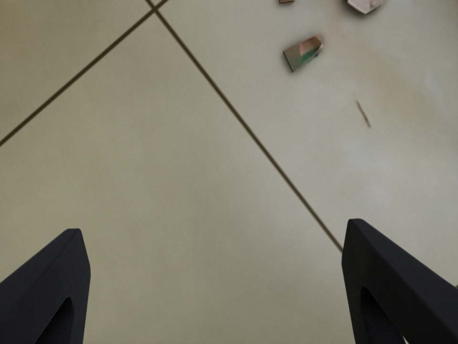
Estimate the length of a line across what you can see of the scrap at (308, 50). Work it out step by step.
True size ≈ 3.7 cm
Edges: (287, 62), (322, 44)
Apparent size = √((322 − 287)² + (62 − 44)²) = 39 px
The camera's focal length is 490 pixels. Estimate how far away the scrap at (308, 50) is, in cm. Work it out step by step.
Distance from the camera = focal length × true size ÷ apparent size = 490 × 3.7 ÷ 39 = 46.5 cm
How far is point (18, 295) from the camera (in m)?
0.078
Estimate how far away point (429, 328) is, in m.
0.071
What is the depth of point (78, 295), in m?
0.104
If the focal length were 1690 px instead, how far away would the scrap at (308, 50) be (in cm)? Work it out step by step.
Distance from the camera = focal length × true size ÷ apparent size = 1690 × 3.7 ÷ 39 = 160.3 cm
